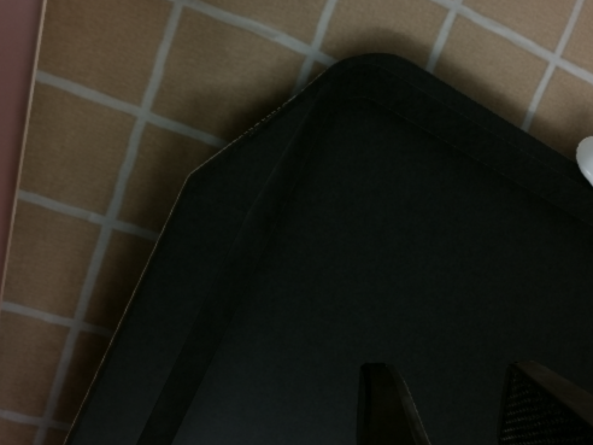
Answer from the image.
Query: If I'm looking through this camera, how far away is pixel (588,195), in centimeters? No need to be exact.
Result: 21 centimeters
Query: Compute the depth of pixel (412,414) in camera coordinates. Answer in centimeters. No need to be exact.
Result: 9 centimeters
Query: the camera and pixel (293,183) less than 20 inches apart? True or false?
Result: true
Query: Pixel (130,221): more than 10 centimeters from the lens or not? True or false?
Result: true
